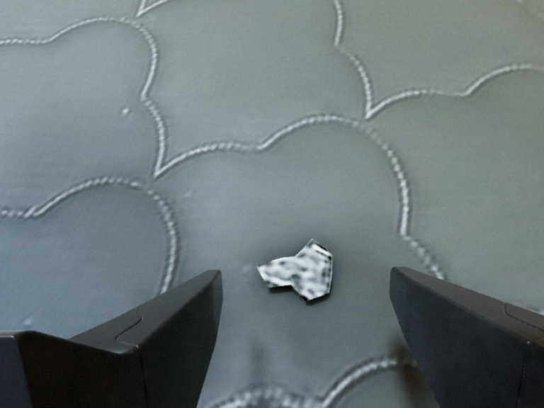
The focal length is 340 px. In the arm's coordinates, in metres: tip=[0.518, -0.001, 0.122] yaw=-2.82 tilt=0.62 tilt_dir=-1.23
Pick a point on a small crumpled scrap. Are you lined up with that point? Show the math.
Small crumpled scrap: at (307, 278)
Spot straight below the gripper: (300, 300)
Offset right in the image ≈ 0.003 m
Offset up in the image ≈ 0.009 m
Image right, in the arm's axes = (cos(yaw), sin(yaw)) = (cos(-2.82), sin(-2.82)) = (-0.949, -0.316)
Image up, in the arm's axes = (-sin(yaw), cos(yaw)) = (0.316, -0.949)
Move = offset right × image right + offset up × image up = 0.003 × (-0.949, -0.316) + 0.009 × (0.316, -0.949) = (0.000, -0.009) m
Goal = tip + move = (0.518, -0.001) + (0.000, -0.009) = (0.518, -0.010) m
Length of the move = √(0.000² + (-0.009)²) = 0.009 m
Lined up (within 0.02 m)? 0.009 < 0.02, so yes
